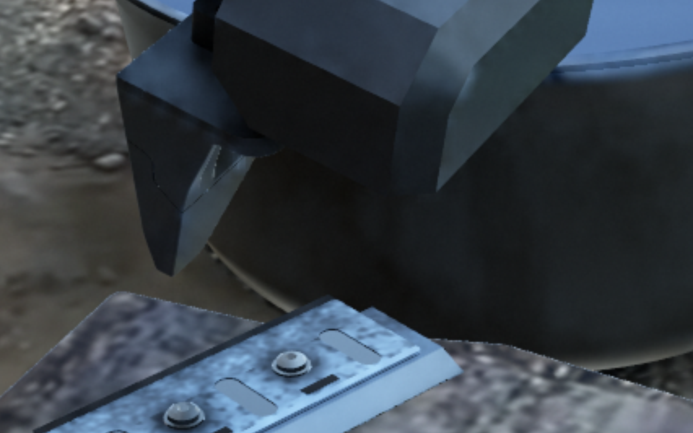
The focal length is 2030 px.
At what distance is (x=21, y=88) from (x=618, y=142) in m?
0.246

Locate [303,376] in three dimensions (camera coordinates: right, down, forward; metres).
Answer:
(-0.008, 0.031, 0.398)

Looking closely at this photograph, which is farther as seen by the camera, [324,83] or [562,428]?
[562,428]

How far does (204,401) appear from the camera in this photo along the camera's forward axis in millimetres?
391

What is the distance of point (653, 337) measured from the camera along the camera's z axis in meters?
0.488

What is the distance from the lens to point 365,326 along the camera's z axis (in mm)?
414

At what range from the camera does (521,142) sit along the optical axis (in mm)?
449

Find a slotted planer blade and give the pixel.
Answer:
(278, 376)

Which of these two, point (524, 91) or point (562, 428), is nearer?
point (524, 91)

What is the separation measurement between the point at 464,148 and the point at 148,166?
0.216 feet

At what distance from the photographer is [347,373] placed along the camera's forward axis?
39.8cm

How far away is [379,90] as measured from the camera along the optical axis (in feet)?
0.988

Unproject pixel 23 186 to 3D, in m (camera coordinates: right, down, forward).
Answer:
(-0.093, -0.009, 0.586)

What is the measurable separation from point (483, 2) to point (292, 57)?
3.0 centimetres

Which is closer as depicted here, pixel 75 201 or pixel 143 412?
pixel 143 412

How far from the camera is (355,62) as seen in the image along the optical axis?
11.92 inches

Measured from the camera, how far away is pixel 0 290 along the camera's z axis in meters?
0.544

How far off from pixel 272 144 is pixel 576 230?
0.151m
